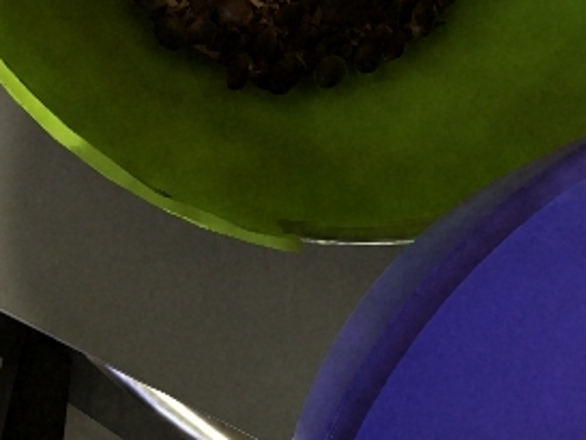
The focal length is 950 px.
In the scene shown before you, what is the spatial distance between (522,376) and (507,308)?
0.047 feet

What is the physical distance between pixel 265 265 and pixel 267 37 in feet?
0.249

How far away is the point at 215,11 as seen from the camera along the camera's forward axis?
0.244 meters

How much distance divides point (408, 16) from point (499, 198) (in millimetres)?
153

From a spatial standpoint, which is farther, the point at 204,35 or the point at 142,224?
the point at 142,224

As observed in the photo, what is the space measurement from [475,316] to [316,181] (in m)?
0.071

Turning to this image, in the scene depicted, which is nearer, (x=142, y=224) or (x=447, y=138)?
(x=447, y=138)

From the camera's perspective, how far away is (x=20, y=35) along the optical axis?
0.194 m

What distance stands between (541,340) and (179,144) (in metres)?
0.093

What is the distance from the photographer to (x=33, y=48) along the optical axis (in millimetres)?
196

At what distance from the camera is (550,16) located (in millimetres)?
249

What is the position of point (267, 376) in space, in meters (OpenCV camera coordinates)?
(-0.008, 0.050, 0.300)

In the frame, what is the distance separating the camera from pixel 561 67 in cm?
24.2

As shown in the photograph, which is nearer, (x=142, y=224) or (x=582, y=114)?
(x=582, y=114)

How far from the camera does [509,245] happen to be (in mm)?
165

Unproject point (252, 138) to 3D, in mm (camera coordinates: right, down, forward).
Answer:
(-10, -20, 235)

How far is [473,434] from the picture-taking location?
171 mm

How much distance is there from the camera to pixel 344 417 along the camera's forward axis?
10.8 cm

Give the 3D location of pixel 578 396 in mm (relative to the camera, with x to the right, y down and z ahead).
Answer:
(54, 33, 177)

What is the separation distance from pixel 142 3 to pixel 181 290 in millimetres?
92

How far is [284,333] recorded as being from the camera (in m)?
0.297
